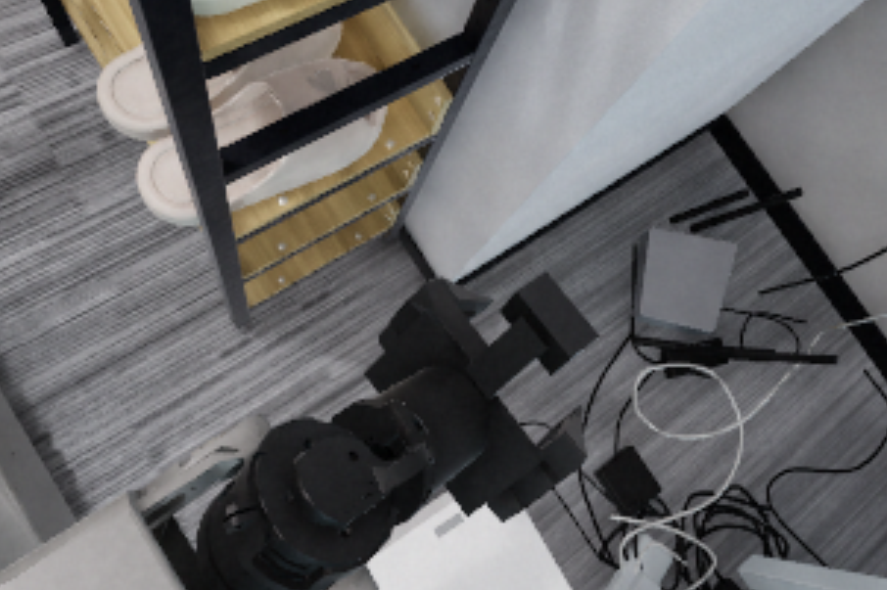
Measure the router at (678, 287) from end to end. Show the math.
True span ≈ 18.1 cm
Endpoints: (671, 328), (689, 235)
Span in the image = √((689 − 671)² + (328 − 235)²) = 95 px
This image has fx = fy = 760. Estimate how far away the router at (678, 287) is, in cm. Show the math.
Distance = focal length × true span ÷ span in the image = 760 × 18.1 ÷ 95 = 144.8 cm
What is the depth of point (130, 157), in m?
1.258
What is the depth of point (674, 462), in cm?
132.6
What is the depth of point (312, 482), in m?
0.300
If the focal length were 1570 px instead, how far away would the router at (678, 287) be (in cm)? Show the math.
Distance = focal length × true span ÷ span in the image = 1570 × 18.1 ÷ 95 = 299.1 cm
